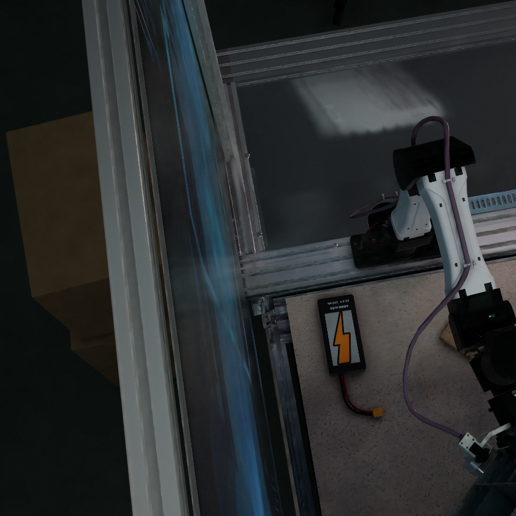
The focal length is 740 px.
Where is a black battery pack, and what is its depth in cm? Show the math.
Position in the image: (343, 307)
Edges: (335, 296), (348, 374)
Apparent size = √((348 - 335)² + (374 - 296)²) = 79 px
Physical size ≈ 15.4 cm
Distance from the camera = focal length · physical size / apparent size = 740 · 15.4 / 79 = 144.3 cm
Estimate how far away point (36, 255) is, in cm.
153.6
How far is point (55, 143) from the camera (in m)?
1.62
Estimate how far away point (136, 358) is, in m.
0.50
